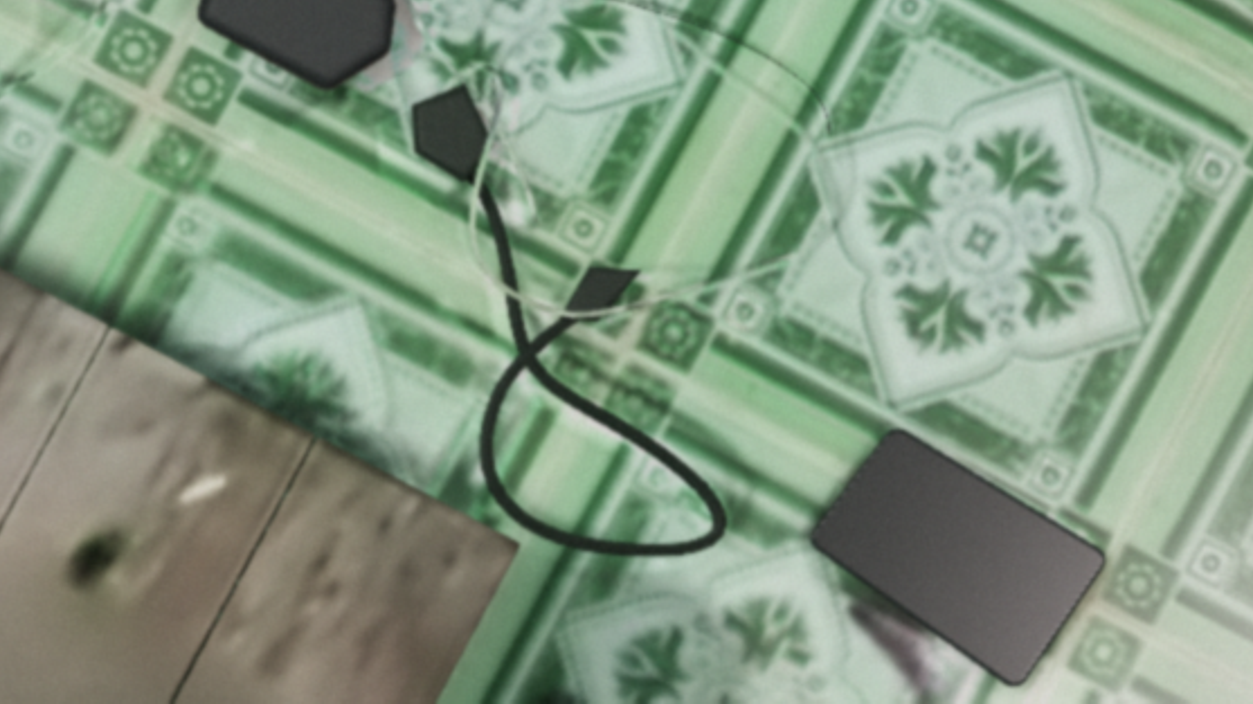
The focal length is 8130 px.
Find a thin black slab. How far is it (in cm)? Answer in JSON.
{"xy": [997, 561], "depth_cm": 460.3}
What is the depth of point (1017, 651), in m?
4.601
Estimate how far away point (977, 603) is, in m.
4.600
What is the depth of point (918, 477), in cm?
460.2
